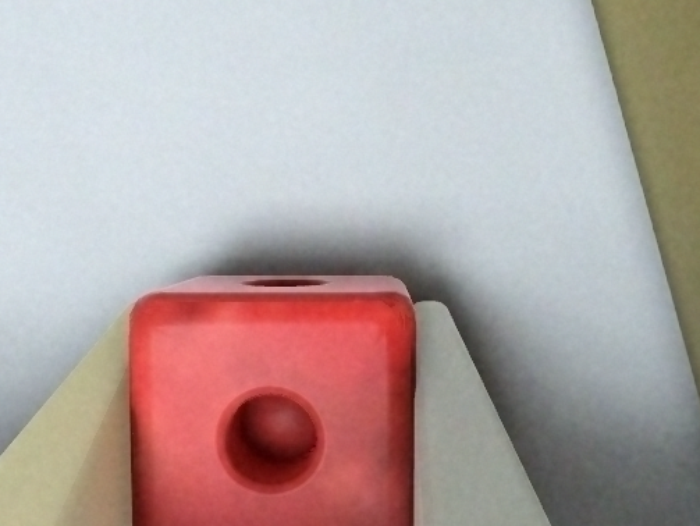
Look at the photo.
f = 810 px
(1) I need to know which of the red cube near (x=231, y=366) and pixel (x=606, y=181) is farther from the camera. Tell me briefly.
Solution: Looking at the red cube near (x=231, y=366) and pixel (x=606, y=181), the one further back is pixel (x=606, y=181).
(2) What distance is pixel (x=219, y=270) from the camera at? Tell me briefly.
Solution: From the lens, pixel (x=219, y=270) is about 13.4cm away.
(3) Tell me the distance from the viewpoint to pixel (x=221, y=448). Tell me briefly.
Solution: The depth of pixel (x=221, y=448) is 9.6cm.
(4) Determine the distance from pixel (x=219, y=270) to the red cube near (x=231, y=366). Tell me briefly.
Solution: The vector from pixel (x=219, y=270) to the red cube near (x=231, y=366) has a length of 4.1cm.
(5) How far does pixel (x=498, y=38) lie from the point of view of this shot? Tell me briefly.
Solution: The estimated depth of pixel (x=498, y=38) from the camera is 12.9cm.
